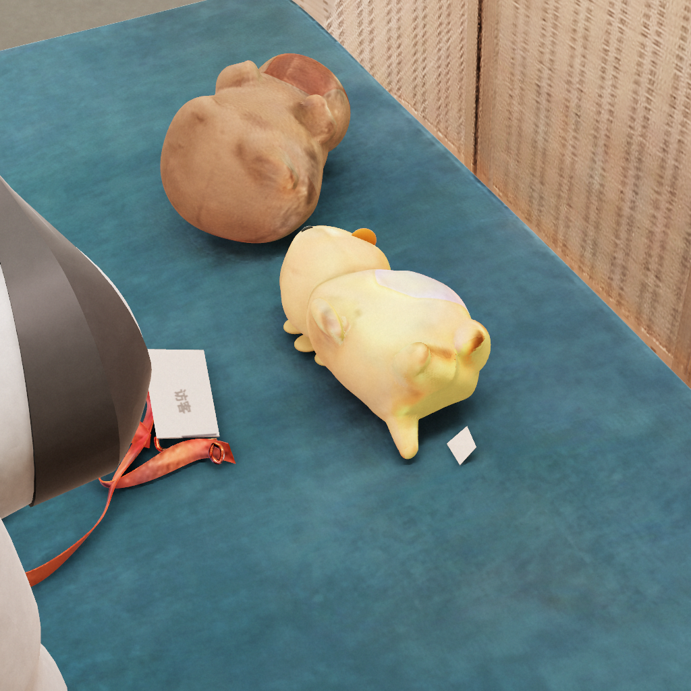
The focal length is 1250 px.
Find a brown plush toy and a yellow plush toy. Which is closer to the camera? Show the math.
Brown plush toy: pixel (269, 140), depth ~ 106.5 cm
Yellow plush toy: pixel (371, 310), depth ~ 91.5 cm
Depths: 91.5 < 106.5
Closer to the camera: yellow plush toy
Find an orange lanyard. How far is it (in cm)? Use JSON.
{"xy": [190, 410], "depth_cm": 96.1}
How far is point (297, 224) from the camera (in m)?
1.109
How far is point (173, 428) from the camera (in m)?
0.946
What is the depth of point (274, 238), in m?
1.115
